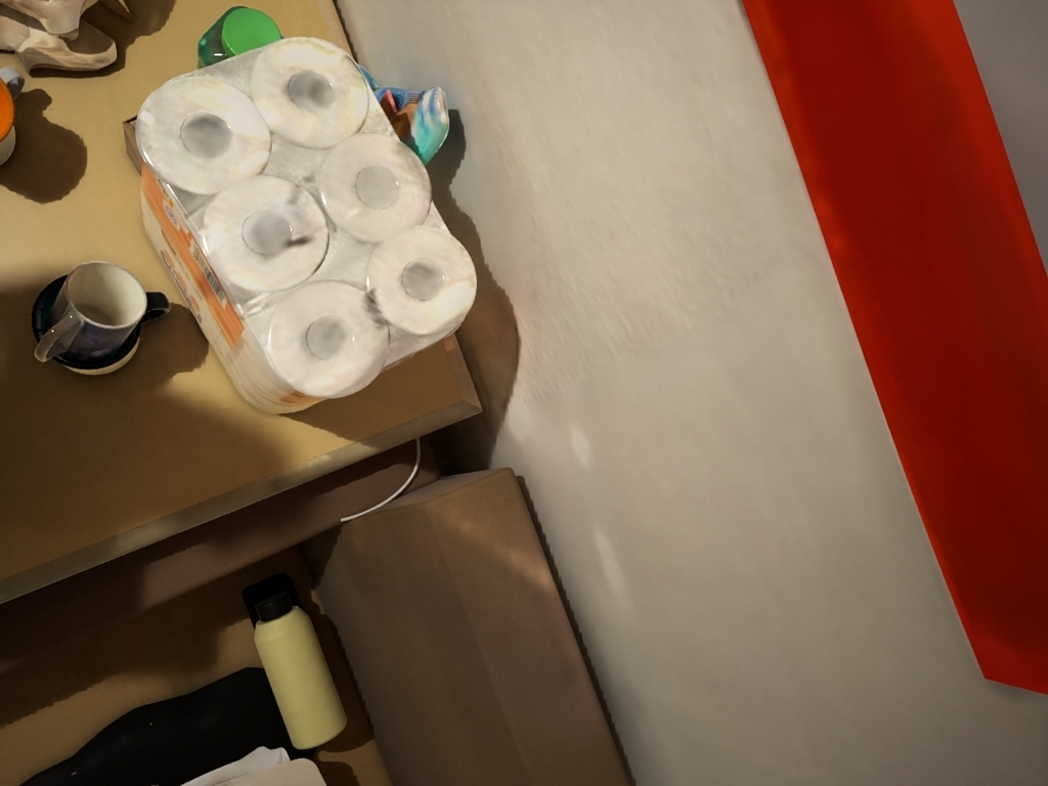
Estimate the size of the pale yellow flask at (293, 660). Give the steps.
True size ≈ 22.0 cm
Opposite edges: (270, 596), (323, 742)
Apparent size = √((323 - 270)² + (742 - 596)²) = 155 px
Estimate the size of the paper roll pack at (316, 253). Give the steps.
True size ≈ 31.8 cm
Opposite edges: (208, 66), (384, 371)
Apparent size = √((384 - 208)² + (371 - 66)²) = 352 px
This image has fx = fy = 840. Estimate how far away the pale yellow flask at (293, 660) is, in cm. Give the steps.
Depth = focal length · true size / apparent size = 840 · 22.0 / 155 = 119.2 cm
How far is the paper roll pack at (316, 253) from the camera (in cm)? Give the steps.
Depth = focal length · true size / apparent size = 840 · 31.8 / 352 = 75.9 cm
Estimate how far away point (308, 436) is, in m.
1.06
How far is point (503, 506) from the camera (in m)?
1.07
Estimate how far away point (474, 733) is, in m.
1.11
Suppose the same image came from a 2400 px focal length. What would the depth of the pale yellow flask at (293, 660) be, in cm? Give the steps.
Depth = focal length · true size / apparent size = 2400 · 22.0 / 155 = 340.6 cm
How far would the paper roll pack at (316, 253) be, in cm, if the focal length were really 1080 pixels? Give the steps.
Depth = focal length · true size / apparent size = 1080 · 31.8 / 352 = 97.6 cm
